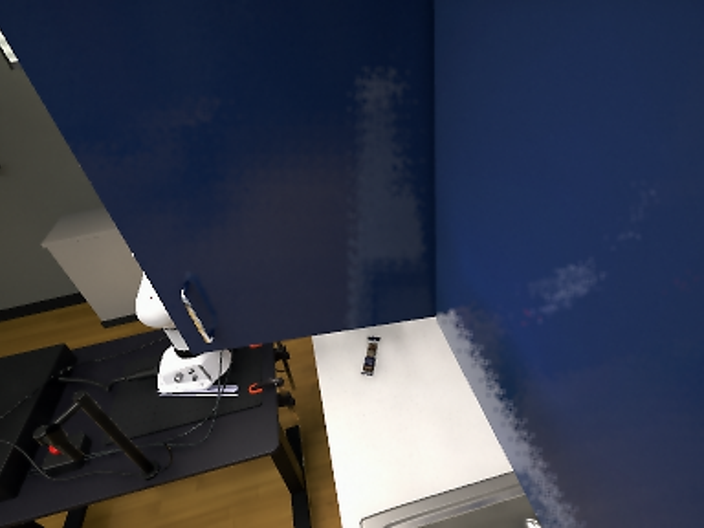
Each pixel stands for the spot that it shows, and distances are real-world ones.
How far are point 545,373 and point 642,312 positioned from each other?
0.457 ft

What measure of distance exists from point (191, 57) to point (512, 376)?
1.514ft

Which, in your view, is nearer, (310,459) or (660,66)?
(660,66)

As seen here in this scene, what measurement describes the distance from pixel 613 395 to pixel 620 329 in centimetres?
5.1

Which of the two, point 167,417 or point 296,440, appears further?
point 296,440

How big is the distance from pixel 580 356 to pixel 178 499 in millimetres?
2183

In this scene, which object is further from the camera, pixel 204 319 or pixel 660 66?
pixel 204 319

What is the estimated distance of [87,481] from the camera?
109.4cm

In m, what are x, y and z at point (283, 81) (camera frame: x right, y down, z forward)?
(-0.073, -0.196, 0.434)

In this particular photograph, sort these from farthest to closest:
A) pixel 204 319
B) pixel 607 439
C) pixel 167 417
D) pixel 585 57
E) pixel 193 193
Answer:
1. pixel 167 417
2. pixel 204 319
3. pixel 193 193
4. pixel 607 439
5. pixel 585 57

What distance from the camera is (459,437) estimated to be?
3.561 ft

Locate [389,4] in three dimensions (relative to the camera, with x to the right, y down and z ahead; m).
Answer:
(0.038, -0.257, 0.397)

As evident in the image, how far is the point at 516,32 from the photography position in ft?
0.886

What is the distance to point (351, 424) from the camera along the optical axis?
116.1 centimetres

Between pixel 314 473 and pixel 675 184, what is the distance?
2.061m

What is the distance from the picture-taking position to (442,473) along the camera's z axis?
3.340 feet

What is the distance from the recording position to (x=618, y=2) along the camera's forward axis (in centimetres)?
18.6

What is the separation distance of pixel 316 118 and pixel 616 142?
327 millimetres

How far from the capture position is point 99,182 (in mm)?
489

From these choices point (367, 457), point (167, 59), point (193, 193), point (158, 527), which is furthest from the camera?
point (158, 527)

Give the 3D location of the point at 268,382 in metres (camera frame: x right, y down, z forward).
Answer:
(-0.249, 0.354, 1.214)

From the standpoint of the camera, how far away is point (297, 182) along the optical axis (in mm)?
507

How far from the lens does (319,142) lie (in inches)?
18.78
